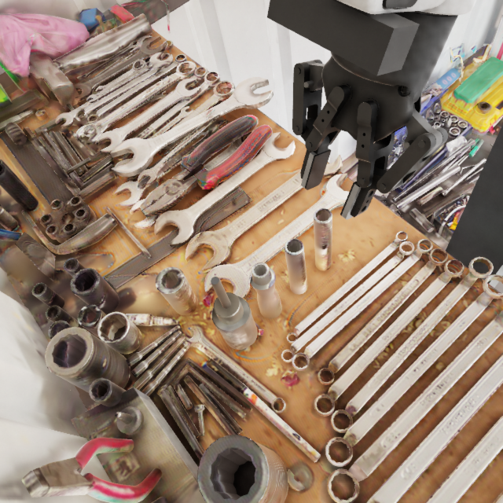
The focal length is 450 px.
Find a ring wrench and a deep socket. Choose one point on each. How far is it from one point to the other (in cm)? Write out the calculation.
Ring wrench: at (405, 295), depth ≈ 47.1 cm
Deep socket: at (172, 284), depth ≈ 48.1 cm
Gap in the image plane ≈ 24.4 cm
Depth gap = 48.1 - 47.1 = 1.0 cm
Distance = sqrt(gap in the image plane^2 + depth gap^2) = sqrt(24.4^2 + 1.0^2) = 24.4 cm
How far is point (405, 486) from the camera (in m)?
0.373
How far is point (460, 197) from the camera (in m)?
1.721
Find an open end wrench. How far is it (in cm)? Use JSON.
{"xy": [165, 64], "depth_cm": 70.0}
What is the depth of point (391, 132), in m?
0.336
